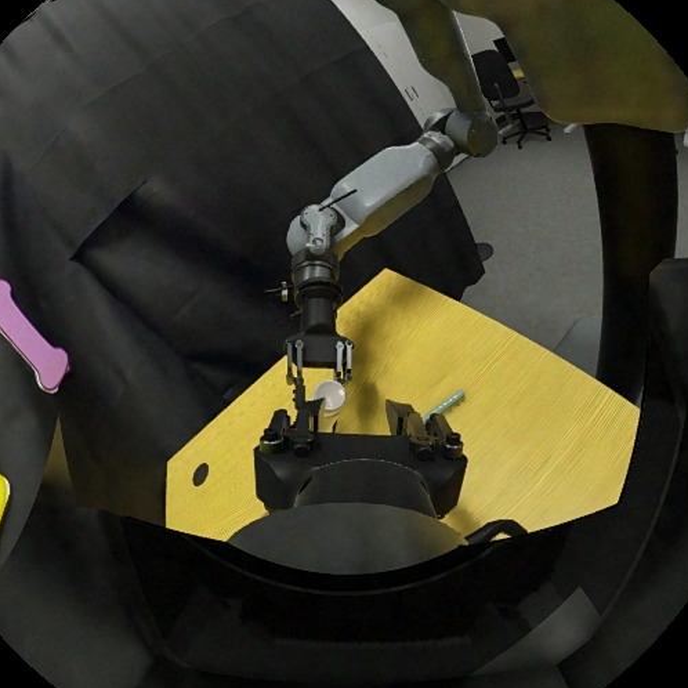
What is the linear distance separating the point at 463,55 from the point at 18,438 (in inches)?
37.86

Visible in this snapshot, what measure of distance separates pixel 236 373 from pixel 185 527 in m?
0.698

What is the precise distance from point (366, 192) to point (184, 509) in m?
0.733

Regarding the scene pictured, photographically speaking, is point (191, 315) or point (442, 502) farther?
point (191, 315)

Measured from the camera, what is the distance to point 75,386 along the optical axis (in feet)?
1.710

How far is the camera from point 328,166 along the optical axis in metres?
1.073

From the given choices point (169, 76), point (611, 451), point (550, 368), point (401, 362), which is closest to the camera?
point (611, 451)

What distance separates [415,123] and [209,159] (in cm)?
90.4

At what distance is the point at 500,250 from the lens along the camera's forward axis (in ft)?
5.398

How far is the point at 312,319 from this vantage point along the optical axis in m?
0.398

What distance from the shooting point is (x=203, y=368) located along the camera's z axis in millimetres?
1069

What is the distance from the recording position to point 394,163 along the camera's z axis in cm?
43.0

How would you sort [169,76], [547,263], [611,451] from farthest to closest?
[547,263] → [169,76] → [611,451]

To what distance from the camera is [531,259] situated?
4.782 feet

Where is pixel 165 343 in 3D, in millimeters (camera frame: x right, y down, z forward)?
(-623, -1, 939)

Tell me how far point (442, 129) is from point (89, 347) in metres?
0.999

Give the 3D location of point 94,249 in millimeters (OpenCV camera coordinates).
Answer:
(-828, -315, 743)

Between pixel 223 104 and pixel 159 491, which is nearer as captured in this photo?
pixel 159 491

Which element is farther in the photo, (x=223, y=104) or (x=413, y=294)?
(x=223, y=104)

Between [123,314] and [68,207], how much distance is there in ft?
1.418

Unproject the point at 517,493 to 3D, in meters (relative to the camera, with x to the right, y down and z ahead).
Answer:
(0.194, 0.166, 0.274)

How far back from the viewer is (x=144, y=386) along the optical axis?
0.769 m

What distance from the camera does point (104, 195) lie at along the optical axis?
2.330ft
